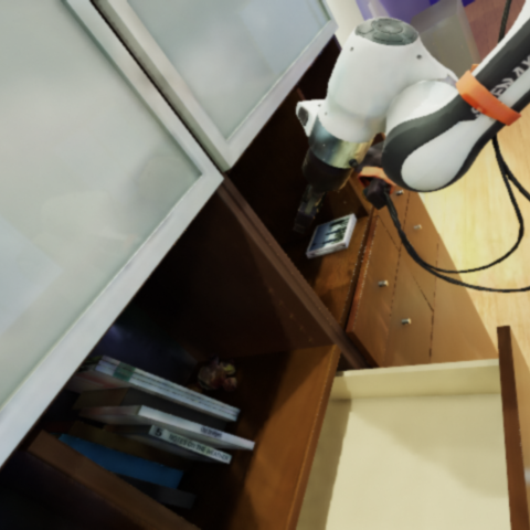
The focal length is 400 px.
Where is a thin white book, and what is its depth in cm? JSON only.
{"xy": [187, 430], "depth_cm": 53.1}
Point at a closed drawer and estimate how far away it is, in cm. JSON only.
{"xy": [362, 316], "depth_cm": 74.9}
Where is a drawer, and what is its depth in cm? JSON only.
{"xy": [412, 304], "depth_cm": 98.1}
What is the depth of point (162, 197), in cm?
44.5
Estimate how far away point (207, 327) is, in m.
0.78
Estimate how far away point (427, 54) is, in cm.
46.6
